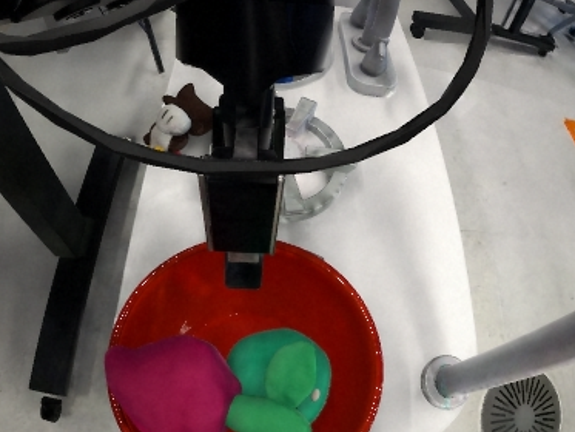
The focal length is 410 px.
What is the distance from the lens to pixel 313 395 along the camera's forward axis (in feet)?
0.65

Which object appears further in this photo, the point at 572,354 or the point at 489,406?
the point at 489,406

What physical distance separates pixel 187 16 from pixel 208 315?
191 millimetres

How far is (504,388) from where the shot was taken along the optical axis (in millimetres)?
722

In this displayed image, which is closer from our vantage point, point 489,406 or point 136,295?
point 136,295

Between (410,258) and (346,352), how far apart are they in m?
0.13

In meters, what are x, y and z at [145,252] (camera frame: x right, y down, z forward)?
(-0.117, 0.029, 0.323)

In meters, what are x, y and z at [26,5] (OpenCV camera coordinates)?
(-0.087, -0.075, 0.107)

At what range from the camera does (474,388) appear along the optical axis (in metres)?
0.24

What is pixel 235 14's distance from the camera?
0.482ft

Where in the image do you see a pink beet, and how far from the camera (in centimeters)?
(204, 408), 17.7 centimeters

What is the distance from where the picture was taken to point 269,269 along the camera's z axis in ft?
0.87

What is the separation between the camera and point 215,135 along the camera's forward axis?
0.19 m

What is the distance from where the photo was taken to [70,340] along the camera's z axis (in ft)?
1.97

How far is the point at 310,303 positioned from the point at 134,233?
6.50 inches

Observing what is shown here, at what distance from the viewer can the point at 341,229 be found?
0.35 m

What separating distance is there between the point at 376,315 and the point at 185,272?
0.16 meters

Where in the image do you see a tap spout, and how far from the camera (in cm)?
[378, 27], 35.6 cm

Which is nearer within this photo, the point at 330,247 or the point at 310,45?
the point at 310,45

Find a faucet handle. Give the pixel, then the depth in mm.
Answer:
(372,59), 424 mm
